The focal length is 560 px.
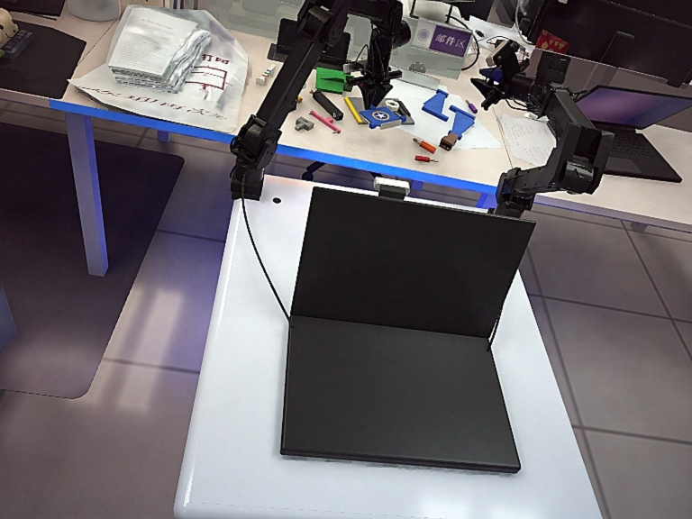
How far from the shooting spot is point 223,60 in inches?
63.01

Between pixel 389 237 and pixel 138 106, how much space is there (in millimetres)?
793

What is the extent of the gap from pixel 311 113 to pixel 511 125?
64.5 centimetres

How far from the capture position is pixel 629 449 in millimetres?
1889

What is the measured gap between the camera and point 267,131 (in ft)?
3.80

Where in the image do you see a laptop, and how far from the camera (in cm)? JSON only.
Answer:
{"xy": [405, 276], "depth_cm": 97.6}

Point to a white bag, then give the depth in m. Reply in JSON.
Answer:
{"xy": [209, 86], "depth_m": 1.484}

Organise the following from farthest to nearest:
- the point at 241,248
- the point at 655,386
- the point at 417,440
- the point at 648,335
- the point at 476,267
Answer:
the point at 648,335 > the point at 655,386 > the point at 241,248 > the point at 476,267 > the point at 417,440

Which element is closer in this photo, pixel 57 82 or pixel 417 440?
pixel 417 440

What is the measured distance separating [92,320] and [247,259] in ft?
3.13

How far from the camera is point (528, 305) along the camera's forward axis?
3.889 feet

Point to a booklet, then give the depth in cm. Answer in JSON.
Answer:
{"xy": [144, 81], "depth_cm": 140.6}

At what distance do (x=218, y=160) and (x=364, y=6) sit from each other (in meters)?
1.49

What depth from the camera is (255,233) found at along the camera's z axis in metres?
1.17

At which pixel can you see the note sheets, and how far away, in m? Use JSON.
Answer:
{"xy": [531, 141], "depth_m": 1.701}

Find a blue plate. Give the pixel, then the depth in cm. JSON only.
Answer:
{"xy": [374, 116], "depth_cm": 144.8}

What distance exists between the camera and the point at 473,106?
1.76 metres

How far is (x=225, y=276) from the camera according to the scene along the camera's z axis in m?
1.07

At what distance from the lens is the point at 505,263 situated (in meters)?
0.98

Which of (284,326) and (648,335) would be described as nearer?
(284,326)

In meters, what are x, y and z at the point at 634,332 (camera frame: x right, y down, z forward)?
(1.186, 0.302, 2.309)

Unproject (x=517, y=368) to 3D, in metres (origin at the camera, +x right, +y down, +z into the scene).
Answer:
(0.321, 0.205, 1.053)
